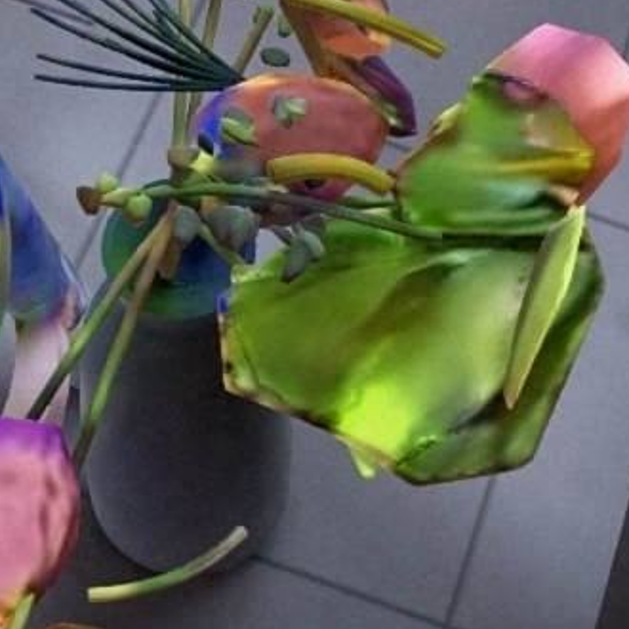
Operator: Any idea how far the flowers @ (330,324) is from the surface at (61,237)?
[A] 30.1 cm
[B] 56.7 cm
Robot: [B]
Operator: closest to cam between the surface at (4,216) and the surface at (418,229)?
[A] the surface at (4,216)
[B] the surface at (418,229)
Robot: [B]
Operator: What's the distance to the flowers @ (330,324) from the camera position?
[A] 4.0 cm
[B] 40.8 cm
[C] 8.7 cm
[D] 18.9 cm
Robot: [B]
Operator: From the camera, how far is the surface at (494,462)?
[A] 39.1 cm
[B] 18.9 cm
Robot: [A]
Operator: How far off is the surface at (485,395) from whoever took this picture?
[A] 70.5 cm
[B] 126.1 cm
[C] 39.4 cm
Robot: [C]
Operator: How far is the surface at (418,229) away from the surface at (494,462)?
[A] 6.9 cm
[B] 3.4 cm
Robot: [A]
Operator: Pick the farther one: the surface at (61,237) or the surface at (101,488).
[A] the surface at (101,488)
[B] the surface at (61,237)
Robot: [B]
